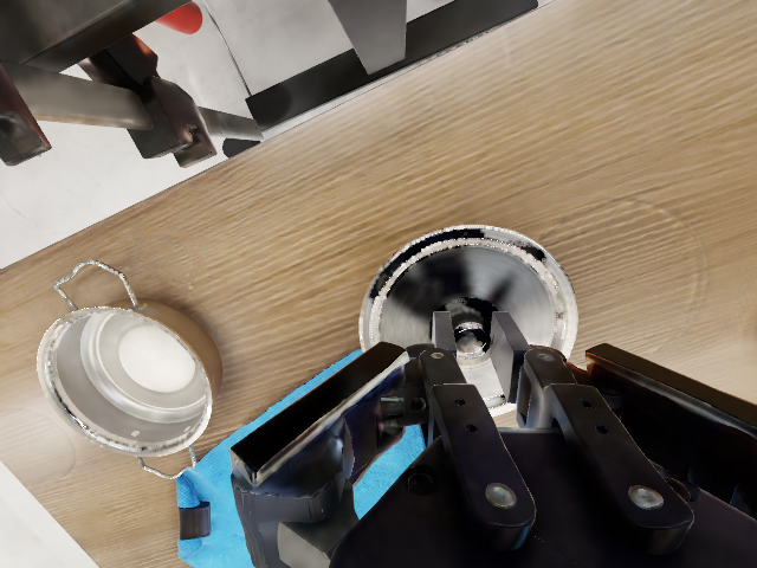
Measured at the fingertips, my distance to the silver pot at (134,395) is twenty-three centimetres.
